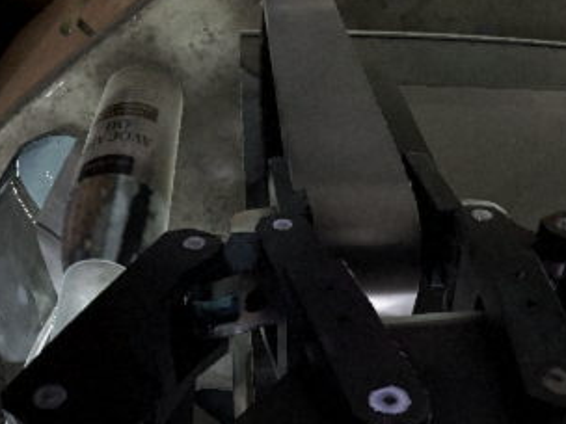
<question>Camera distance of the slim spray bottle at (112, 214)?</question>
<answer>The camera is 25.9 cm from the slim spray bottle at (112, 214).</answer>
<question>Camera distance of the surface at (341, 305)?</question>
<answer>The camera is 9.4 cm from the surface at (341, 305).</answer>
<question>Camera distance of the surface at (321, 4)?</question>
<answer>The camera is 24.7 cm from the surface at (321, 4).</answer>
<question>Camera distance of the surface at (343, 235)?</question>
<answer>The camera is 14.2 cm from the surface at (343, 235).</answer>
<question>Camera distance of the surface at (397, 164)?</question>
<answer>The camera is 15.7 cm from the surface at (397, 164).</answer>
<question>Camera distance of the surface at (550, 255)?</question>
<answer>The camera is 12.5 cm from the surface at (550, 255).</answer>
